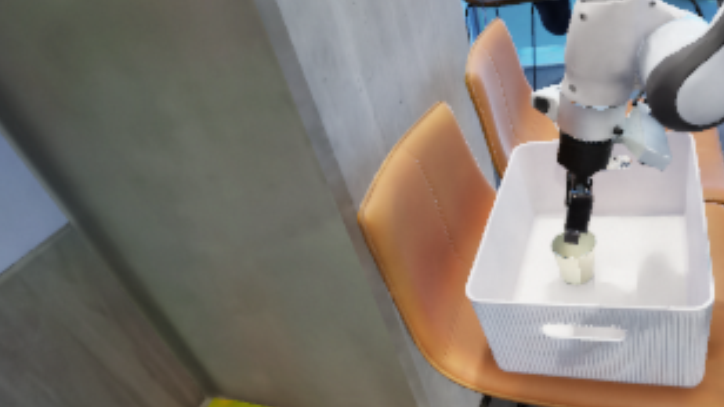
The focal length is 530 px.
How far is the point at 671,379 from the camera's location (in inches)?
23.55

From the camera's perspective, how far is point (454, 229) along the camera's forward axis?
89.2 centimetres

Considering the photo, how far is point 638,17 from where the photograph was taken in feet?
1.770

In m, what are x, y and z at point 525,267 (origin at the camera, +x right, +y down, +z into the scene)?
(0.310, 0.108, 0.875)

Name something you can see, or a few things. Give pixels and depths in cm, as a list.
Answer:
- black seat (504, 1): 216.6 cm
- tan chair (421, 231): 79.2 cm

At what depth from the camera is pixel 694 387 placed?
60.0cm

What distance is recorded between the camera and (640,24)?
54.7 centimetres

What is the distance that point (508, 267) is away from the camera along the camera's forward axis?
2.680 feet

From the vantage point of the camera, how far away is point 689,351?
21.72 inches

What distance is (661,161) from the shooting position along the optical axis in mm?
592
